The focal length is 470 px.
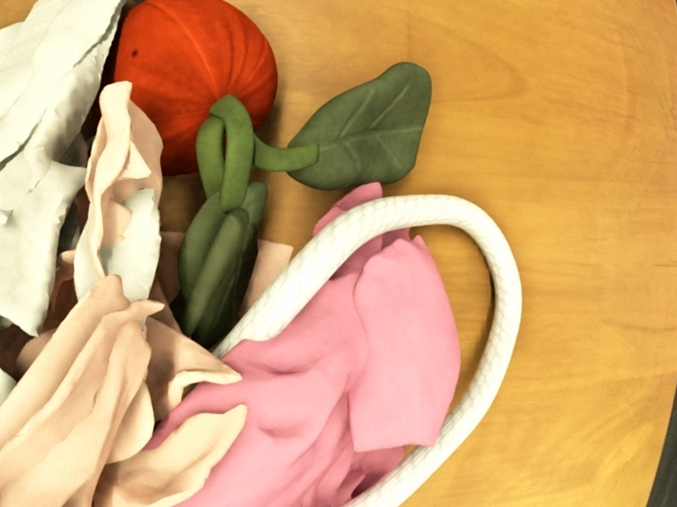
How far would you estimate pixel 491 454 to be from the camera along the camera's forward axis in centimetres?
24.9

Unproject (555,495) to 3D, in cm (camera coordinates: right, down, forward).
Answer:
(14.4, 15.9, 26.1)

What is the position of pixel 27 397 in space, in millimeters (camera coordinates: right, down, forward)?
(-65, 30, 81)

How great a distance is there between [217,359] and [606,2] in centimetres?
31.7

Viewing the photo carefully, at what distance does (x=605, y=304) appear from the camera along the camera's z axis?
0.258m

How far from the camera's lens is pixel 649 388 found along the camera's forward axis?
27.1 centimetres

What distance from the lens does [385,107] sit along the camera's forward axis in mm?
181

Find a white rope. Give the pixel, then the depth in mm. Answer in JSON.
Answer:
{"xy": [399, 210], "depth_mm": 188}

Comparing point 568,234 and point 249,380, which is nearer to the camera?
point 249,380

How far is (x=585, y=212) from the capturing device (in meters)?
0.252

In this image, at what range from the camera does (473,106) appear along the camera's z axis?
0.773 ft

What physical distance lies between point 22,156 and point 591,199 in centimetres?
27.8

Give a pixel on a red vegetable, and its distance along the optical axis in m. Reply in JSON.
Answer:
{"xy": [220, 86], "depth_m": 0.150}

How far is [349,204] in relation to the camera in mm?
202

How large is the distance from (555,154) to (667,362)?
175mm

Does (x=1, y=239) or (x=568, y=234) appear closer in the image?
(x=1, y=239)

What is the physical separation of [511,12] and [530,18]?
14 millimetres

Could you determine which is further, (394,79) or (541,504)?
(541,504)

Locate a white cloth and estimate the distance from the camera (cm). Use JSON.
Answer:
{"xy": [17, 153], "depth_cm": 10.6}

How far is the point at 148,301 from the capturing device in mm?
116
